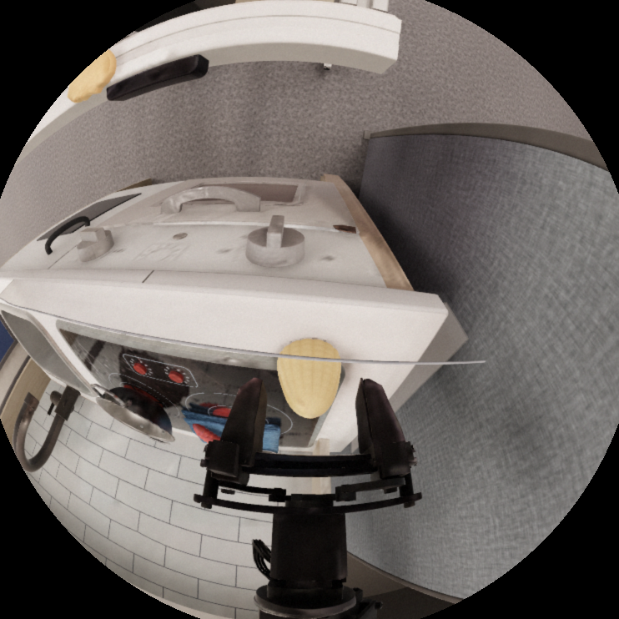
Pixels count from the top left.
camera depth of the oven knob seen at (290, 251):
0.137 meters.
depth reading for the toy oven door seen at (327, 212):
0.238 meters.
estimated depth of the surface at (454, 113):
0.418 meters.
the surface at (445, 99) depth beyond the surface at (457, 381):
0.207 meters.
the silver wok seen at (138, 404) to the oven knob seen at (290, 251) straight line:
0.191 meters.
